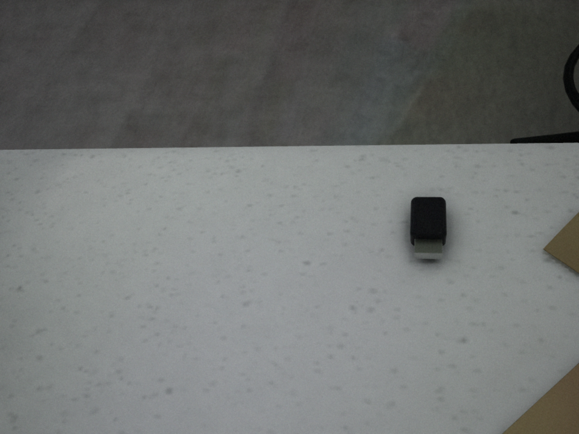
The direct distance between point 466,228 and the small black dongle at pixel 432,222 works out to 2 cm.
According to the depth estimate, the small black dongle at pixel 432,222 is 26 cm from the camera.
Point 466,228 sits 26 cm from the camera.
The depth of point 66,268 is 29 cm.
